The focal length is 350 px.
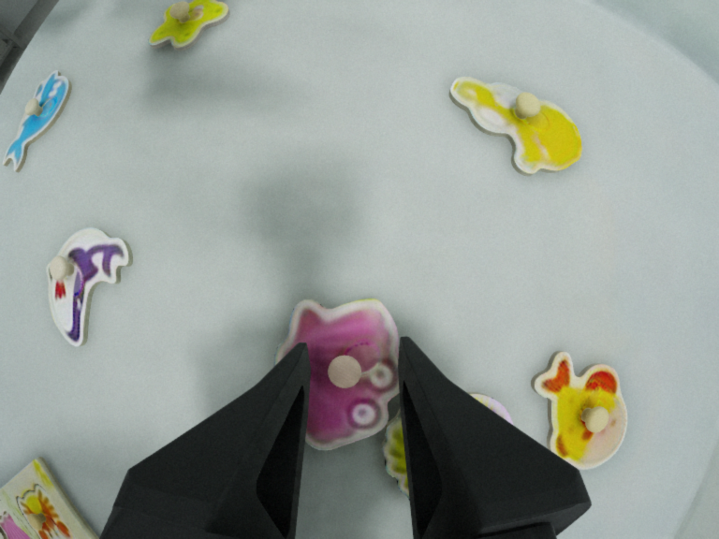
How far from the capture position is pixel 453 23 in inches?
5.86

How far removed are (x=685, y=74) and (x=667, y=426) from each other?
9.76 inches

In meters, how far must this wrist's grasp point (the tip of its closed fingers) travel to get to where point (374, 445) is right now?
0.05

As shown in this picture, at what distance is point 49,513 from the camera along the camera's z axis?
0.12m

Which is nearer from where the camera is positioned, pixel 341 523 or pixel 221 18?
pixel 341 523

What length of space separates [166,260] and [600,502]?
9.82 inches

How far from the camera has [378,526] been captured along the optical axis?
0.413 ft

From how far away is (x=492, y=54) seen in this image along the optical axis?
0.15 m

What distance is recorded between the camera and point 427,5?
15.0cm

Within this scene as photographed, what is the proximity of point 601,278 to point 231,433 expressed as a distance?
16.0 cm

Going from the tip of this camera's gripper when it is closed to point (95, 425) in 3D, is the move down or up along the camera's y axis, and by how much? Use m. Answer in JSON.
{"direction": "down", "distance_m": 0.051}

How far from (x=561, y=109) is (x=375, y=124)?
9.4 centimetres

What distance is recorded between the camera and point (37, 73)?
0.498 feet

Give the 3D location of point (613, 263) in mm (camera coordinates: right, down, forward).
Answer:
(122, -3, 136)

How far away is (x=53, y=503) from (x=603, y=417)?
11.84 inches

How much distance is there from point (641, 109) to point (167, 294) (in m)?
0.28

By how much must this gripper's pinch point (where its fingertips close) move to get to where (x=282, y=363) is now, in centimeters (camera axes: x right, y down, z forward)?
(-2.0, -0.2, -2.1)

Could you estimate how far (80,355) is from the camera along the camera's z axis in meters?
0.13

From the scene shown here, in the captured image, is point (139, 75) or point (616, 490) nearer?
point (616, 490)

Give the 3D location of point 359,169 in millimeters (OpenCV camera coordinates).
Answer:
(0, -41, 141)

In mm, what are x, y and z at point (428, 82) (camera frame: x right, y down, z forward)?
(32, -87, 145)

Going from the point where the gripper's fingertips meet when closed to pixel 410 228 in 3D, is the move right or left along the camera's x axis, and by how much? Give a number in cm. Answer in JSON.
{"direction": "right", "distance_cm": 2.3}

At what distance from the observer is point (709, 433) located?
0.412 feet

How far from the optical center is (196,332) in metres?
0.13
